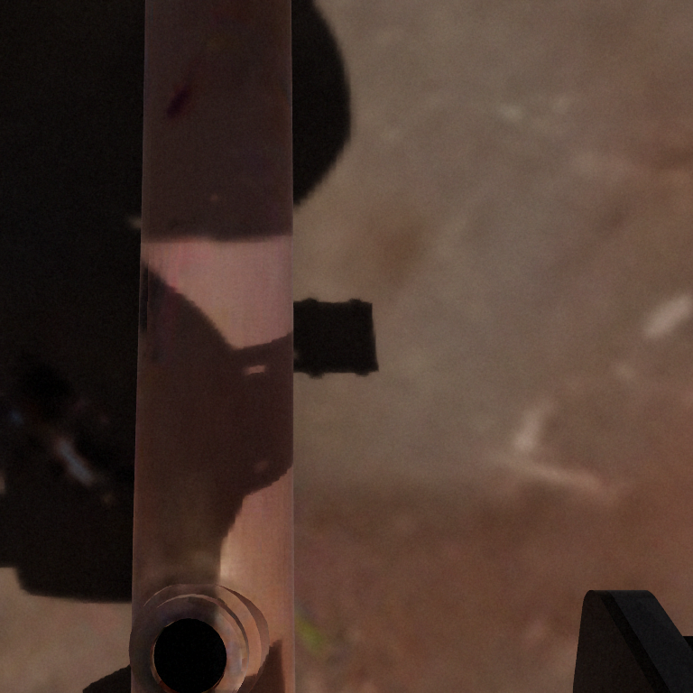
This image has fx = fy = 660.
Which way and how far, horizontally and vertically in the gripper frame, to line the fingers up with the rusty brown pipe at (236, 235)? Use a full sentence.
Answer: The alignment correction needed for the rusty brown pipe at (236, 235) in gripper coordinates is 0.6 in left and 1.6 in up.
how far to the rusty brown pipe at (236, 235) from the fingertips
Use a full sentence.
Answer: Measured at the fingertips, my distance to the rusty brown pipe at (236, 235) is 4.1 in.
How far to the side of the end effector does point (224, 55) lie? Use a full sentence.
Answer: The side-to-side move that centers the gripper on point (224, 55) is 0.8 in left.
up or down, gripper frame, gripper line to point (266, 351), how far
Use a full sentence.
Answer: In the tool frame, the up-or-down offset from the tool line to point (266, 351) is 0.5 in up.
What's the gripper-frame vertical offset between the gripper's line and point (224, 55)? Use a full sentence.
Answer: Relative to where the jaws point in the wrist view, point (224, 55) is 3.4 in up.
